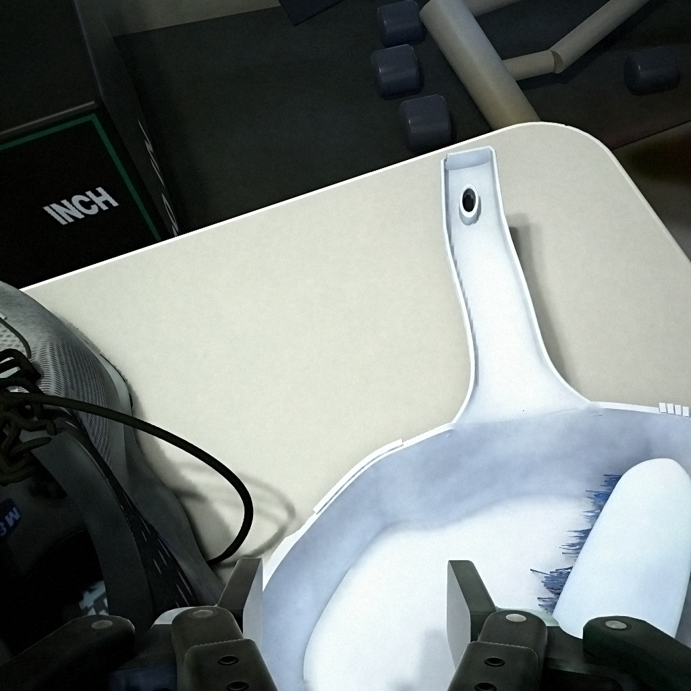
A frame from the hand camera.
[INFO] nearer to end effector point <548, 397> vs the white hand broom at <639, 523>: The white hand broom
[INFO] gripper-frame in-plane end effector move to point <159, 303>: Left by 106 mm, then up by 78 mm
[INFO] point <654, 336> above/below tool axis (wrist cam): Up by 61 mm
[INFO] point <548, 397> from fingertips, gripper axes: Right by 83 mm, then up by 37 mm, then forward by 126 mm
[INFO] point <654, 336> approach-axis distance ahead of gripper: 193 mm
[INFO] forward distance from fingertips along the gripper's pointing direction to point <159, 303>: 235 mm
